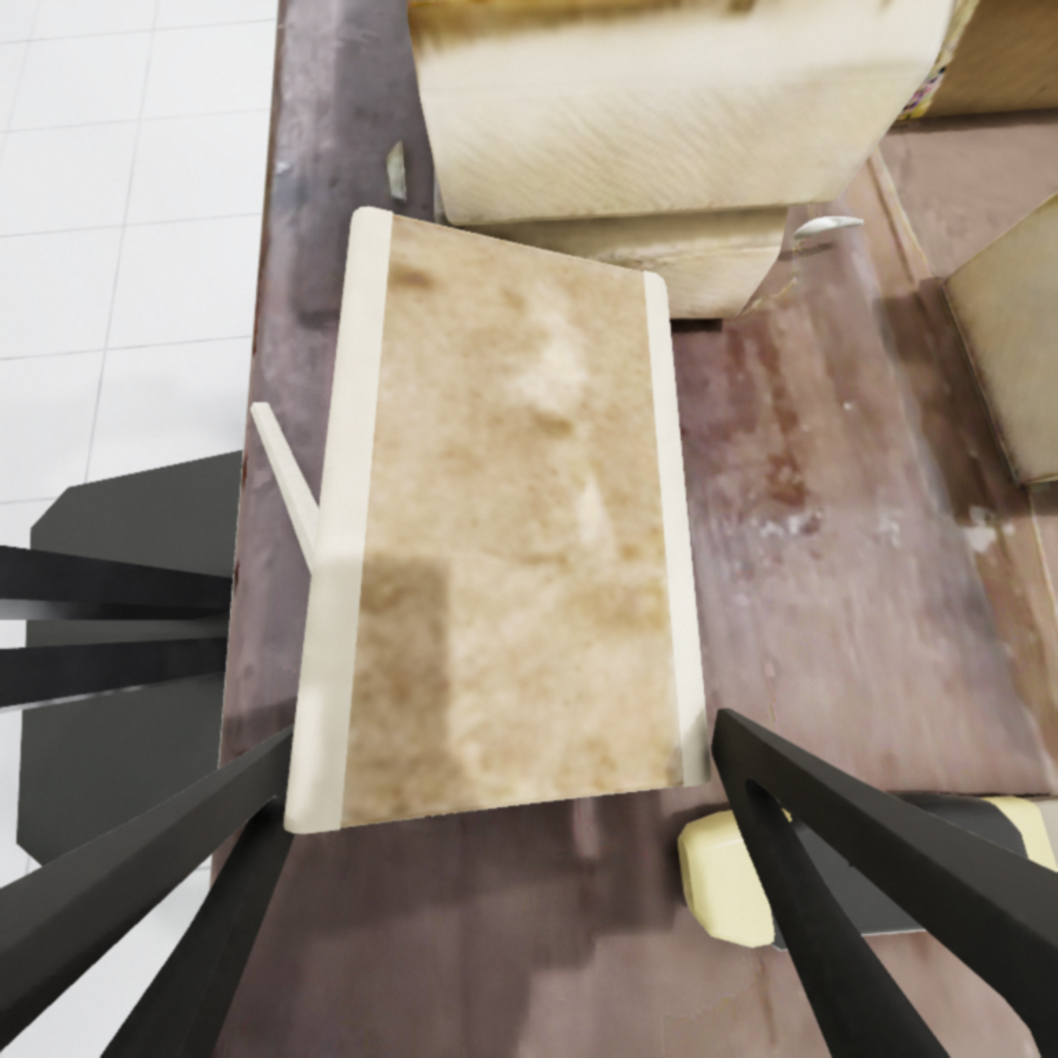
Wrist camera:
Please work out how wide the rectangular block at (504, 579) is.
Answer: Around 0.093 m.
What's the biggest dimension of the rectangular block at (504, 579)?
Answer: Around 0.146 m.
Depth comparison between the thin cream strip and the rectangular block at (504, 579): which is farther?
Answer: The thin cream strip.
